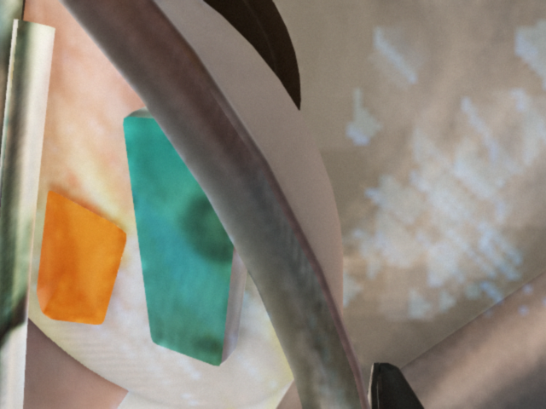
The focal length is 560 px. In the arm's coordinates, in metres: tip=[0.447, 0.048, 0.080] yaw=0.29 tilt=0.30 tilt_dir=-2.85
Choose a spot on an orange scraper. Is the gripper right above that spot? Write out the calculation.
Orange scraper: pixel (84, 275)
Where the gripper would land: (438, 170)
Gap right in the image ≈ -0.091 m
Gap up in the image ≈ -0.020 m
Image right, in the arm's axes = (cos(yaw), sin(yaw)) = (cos(0.29), sin(0.29)) = (0.958, 0.286)
Image up, in the arm's axes = (-sin(yaw), cos(yaw)) = (-0.286, 0.958)
Move = gap right · image right + gap up · image up = -0.091 · (0.958, 0.286) + (-0.020) · (-0.286, 0.958) = (-0.081, -0.045) m
Target = tip + move = (0.447, 0.048) + (-0.081, -0.045) = (0.366, 0.003) m
Distance to move = √((-0.081)² + (-0.045)²) = 0.093 m
Lined up (within 0.02 m)? 0.093 ≥ 0.02, so no
